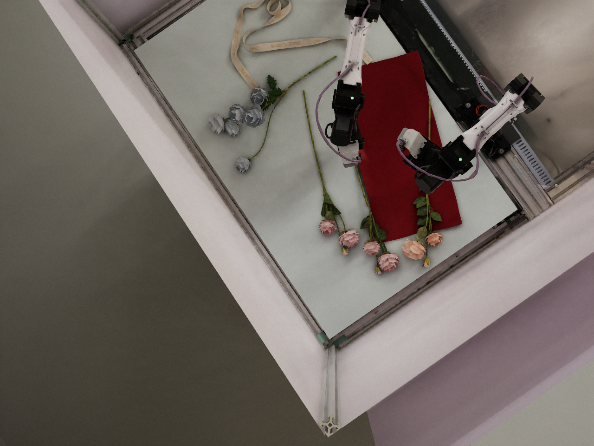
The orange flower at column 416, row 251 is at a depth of 2.27 metres.
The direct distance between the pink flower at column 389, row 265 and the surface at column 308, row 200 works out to 0.32 metres.
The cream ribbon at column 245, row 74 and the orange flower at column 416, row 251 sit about 0.77 metres from each other.
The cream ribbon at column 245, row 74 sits 2.38 metres from the camera.
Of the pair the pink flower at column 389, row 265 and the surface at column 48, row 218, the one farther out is the surface at column 48, row 218.
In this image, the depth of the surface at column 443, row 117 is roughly 2.35 metres.
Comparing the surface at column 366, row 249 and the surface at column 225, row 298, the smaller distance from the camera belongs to the surface at column 366, row 249.
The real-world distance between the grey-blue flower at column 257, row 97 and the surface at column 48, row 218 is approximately 1.33 metres.
